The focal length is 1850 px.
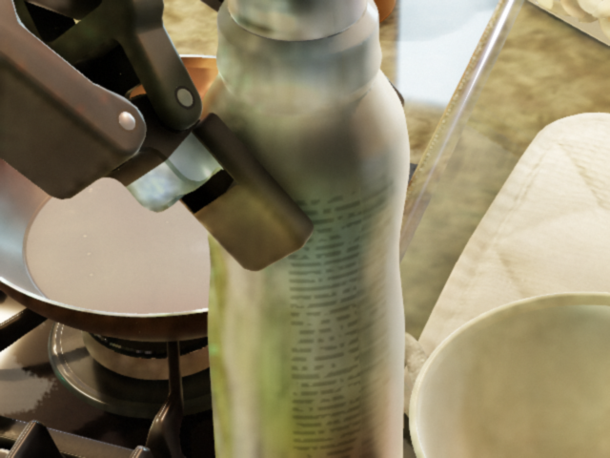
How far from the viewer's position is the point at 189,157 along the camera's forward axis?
41.5 centimetres

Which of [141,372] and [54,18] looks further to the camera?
[141,372]

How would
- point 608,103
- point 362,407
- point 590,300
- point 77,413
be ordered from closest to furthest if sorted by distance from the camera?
1. point 362,407
2. point 590,300
3. point 608,103
4. point 77,413

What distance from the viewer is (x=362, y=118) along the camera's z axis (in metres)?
0.428

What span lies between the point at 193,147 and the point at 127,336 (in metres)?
0.393

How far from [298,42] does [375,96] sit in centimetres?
2.8

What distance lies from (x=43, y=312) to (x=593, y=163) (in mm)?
247

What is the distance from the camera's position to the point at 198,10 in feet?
3.824

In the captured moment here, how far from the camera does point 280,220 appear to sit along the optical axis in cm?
42.4

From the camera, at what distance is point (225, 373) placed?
47.6 cm

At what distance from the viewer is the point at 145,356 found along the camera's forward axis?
2.870ft

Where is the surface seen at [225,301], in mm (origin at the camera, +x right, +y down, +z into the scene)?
(-20, 18, 463)

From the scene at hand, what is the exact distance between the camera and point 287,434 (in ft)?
1.560

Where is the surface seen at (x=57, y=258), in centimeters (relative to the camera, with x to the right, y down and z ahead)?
(-11.7, 1.4, 87.3)

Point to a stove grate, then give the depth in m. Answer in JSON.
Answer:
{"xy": [162, 447], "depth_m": 0.796}

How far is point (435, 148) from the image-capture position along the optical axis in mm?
761

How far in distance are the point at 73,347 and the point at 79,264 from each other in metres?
0.058

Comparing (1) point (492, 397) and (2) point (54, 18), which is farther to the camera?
(1) point (492, 397)
